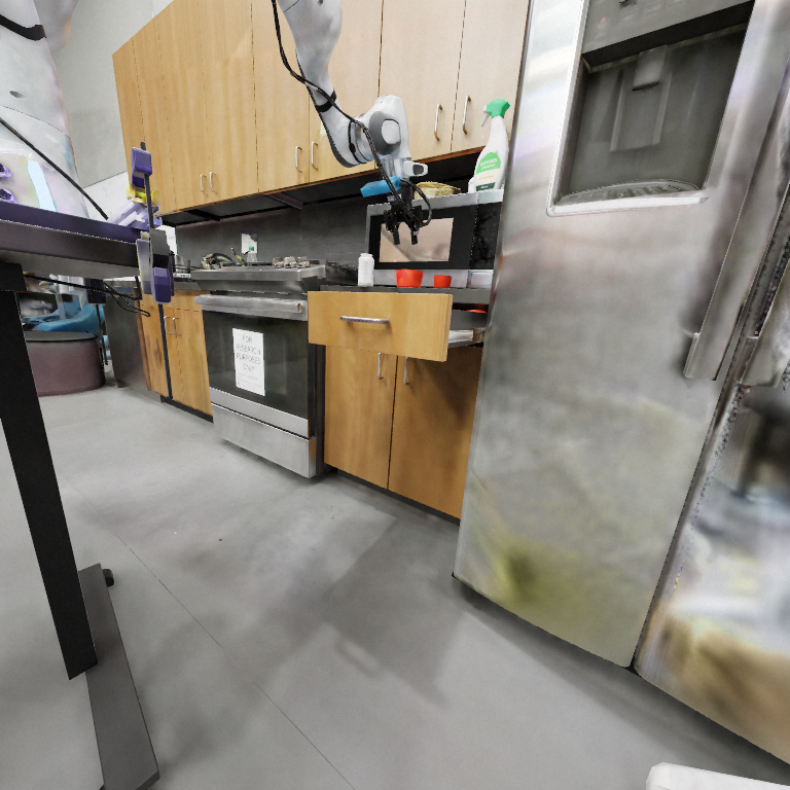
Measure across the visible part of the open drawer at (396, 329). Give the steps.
True size ≈ 11.4 cm
Endpoints: (395, 354), (398, 293)
Size in the image = √((398 - 395)² + (354 - 293)²) = 61 px
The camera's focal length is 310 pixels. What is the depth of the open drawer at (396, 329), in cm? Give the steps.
Depth = focal length · true size / size in the image = 310 · 11.4 / 61 = 57.9 cm
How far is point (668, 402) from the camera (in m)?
0.531
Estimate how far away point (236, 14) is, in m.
1.543
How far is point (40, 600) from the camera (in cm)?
78.4
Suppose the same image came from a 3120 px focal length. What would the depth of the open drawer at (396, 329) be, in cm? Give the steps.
Depth = focal length · true size / size in the image = 3120 · 11.4 / 61 = 583.1 cm
